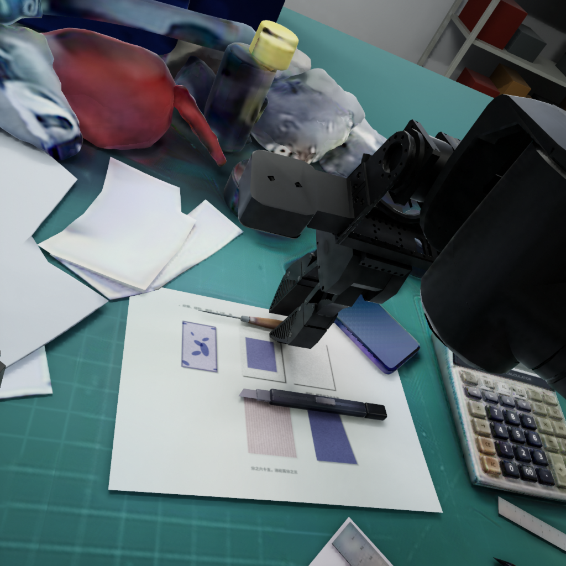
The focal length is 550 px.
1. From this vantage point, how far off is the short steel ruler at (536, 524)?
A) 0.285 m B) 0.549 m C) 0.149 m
B
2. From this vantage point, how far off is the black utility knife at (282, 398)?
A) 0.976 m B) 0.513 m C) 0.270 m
B
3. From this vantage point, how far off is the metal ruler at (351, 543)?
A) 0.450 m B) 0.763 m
A
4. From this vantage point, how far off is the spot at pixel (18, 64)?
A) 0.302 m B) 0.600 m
B
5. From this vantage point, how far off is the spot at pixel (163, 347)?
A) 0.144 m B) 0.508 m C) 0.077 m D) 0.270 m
B
